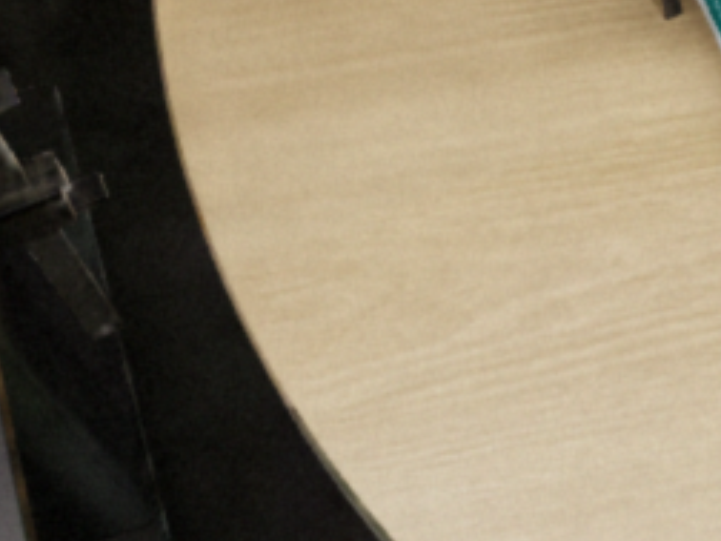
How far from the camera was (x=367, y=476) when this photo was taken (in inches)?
37.97

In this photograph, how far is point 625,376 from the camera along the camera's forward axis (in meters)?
0.965

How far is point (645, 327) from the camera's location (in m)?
0.971

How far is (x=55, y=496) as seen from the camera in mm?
1529

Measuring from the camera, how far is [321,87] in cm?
102.5

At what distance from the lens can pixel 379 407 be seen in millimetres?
974

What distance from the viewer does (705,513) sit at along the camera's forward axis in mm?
942
